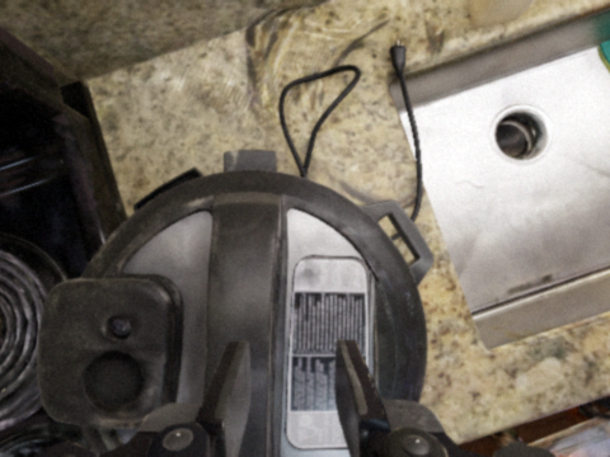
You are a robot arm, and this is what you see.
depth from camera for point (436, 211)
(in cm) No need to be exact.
60 centimetres, roughly.
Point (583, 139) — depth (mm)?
Estimated at 623 millimetres.
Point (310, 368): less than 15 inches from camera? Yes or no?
yes
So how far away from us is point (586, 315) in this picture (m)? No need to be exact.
0.48 metres.
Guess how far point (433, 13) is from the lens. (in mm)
The camera is 473 millimetres from point (433, 13).
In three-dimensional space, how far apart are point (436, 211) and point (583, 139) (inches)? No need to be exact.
Looks like 12 inches.
